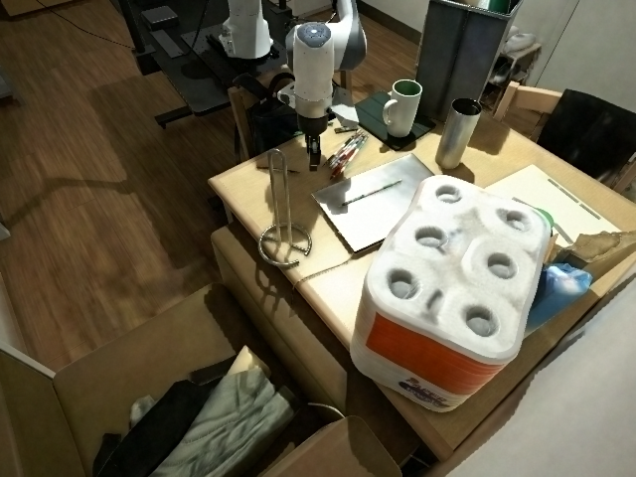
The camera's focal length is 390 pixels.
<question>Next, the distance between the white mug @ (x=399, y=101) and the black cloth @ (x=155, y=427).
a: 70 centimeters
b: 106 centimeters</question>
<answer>b: 106 centimeters</answer>
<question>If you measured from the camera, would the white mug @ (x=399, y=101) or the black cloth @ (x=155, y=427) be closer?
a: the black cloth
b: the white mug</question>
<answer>a: the black cloth</answer>
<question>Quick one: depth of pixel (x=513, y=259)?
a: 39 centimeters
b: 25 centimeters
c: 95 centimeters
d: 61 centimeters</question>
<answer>d: 61 centimeters</answer>
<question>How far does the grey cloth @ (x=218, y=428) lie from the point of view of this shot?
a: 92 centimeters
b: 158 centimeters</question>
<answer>a: 92 centimeters</answer>
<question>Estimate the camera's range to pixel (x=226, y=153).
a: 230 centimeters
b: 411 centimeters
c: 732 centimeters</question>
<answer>a: 230 centimeters</answer>
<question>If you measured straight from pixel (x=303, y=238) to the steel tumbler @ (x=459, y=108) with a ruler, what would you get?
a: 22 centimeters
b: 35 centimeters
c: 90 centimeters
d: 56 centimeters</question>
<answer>d: 56 centimeters</answer>
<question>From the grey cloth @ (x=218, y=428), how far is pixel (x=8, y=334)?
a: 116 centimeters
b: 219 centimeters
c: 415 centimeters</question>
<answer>a: 116 centimeters</answer>
